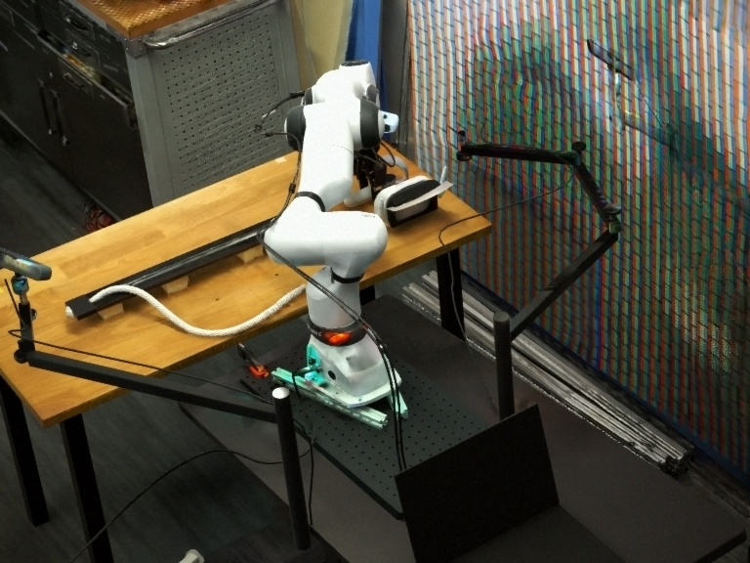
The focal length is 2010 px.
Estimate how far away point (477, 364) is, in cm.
444.2
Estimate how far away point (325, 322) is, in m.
4.260
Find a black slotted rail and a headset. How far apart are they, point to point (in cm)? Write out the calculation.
Black slotted rail: pixel (108, 308), depth ≈ 467.8 cm
Headset: pixel (400, 201), depth ≈ 480.5 cm
Offset in the image plane ≈ 72.7 cm
Depth offset = 480.5 - 467.8 = 12.7 cm
Distance = √(offset in the image plane² + depth offset²) = √(72.7² + 12.7²) = 73.8 cm
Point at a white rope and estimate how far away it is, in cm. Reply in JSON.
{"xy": [195, 332], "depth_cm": 460.2}
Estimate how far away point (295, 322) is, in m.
5.849
